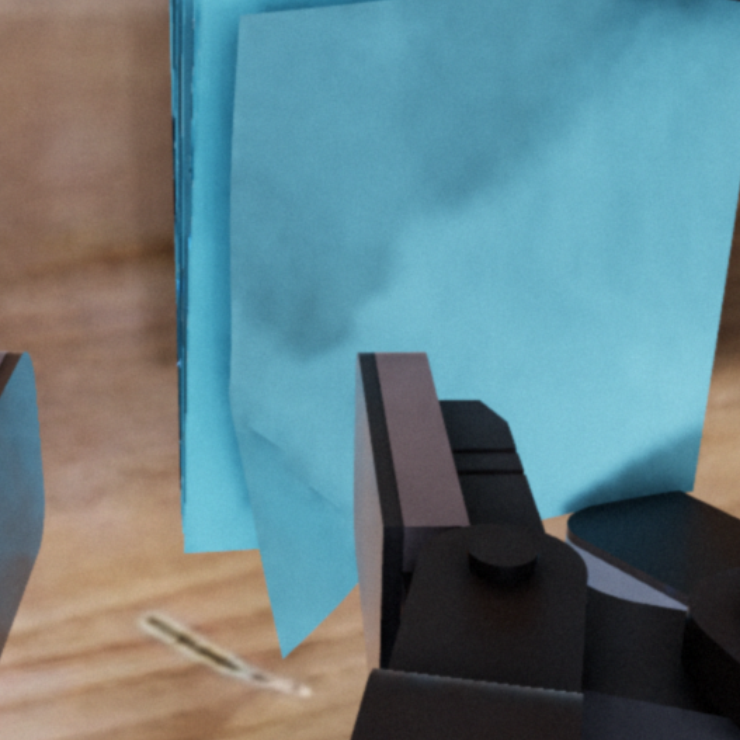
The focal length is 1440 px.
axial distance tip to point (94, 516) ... 80 mm
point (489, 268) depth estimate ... 180 mm
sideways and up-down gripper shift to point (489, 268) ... 34 mm to the right, then 5 mm up
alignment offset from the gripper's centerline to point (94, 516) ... 23 mm to the left, then 51 mm down
